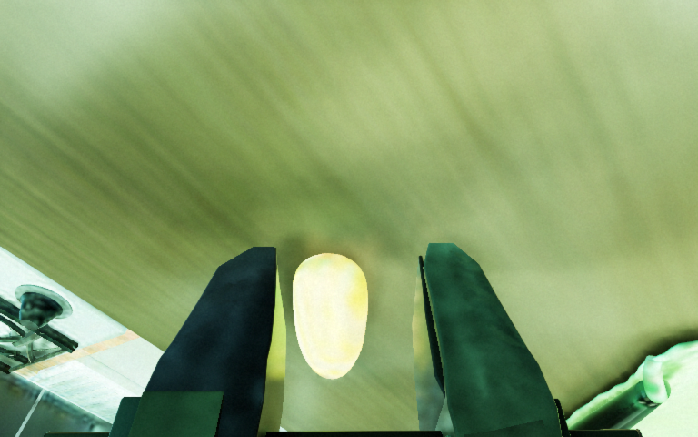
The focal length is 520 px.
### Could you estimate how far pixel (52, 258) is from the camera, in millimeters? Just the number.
153

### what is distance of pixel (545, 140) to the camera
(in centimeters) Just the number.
9.9

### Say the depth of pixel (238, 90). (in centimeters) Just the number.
10.1

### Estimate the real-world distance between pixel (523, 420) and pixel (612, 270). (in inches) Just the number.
2.4

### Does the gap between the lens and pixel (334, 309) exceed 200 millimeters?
No.

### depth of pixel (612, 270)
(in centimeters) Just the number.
12.3

